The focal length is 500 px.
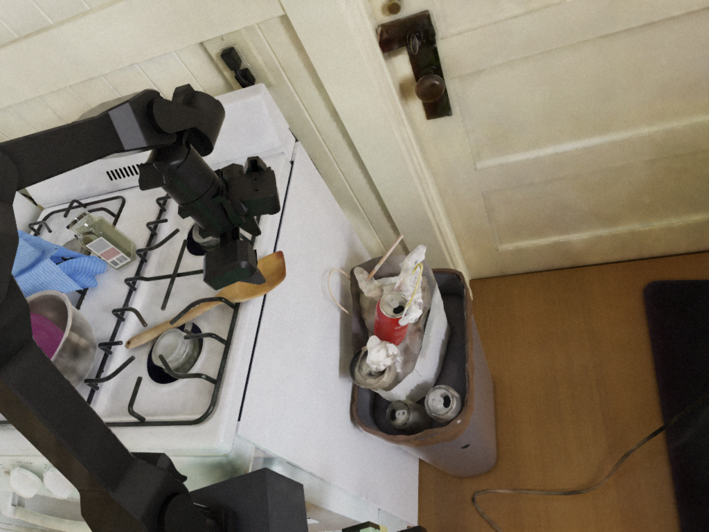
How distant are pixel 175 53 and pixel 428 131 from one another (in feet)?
1.807

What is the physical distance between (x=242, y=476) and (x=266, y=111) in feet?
1.887

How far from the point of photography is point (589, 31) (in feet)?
2.993

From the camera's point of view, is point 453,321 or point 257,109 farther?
point 453,321

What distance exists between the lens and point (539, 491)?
126.9 cm

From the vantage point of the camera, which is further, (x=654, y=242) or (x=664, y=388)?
(x=654, y=242)

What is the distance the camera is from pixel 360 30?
0.829 metres

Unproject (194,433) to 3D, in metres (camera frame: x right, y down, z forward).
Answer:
(-0.205, 0.214, 0.642)

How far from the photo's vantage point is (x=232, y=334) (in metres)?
0.711

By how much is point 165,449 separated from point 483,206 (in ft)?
3.273

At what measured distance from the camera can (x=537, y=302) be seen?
1543 millimetres

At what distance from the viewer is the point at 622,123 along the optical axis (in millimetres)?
1093

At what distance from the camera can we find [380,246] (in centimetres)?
134.9

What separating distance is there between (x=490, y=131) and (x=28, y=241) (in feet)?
3.258

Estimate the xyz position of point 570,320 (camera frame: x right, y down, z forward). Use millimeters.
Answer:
(636, 160, 1478)

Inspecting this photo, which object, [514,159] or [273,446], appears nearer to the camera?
[273,446]

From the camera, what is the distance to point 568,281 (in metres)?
1.543

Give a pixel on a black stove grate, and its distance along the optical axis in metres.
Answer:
(95, 382), 0.718 metres
